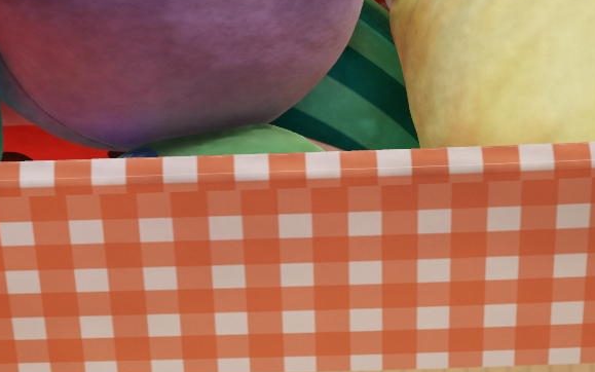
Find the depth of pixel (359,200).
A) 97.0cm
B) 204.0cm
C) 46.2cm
C)
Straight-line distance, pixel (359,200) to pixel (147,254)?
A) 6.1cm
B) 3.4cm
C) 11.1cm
B)
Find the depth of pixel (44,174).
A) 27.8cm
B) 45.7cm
B)
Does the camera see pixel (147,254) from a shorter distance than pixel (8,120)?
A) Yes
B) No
A)
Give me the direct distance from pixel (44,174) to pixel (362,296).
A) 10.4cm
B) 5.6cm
B)
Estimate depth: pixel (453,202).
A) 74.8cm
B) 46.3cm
B)
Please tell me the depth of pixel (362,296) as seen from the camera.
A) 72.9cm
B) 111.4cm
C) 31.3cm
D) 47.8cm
D)
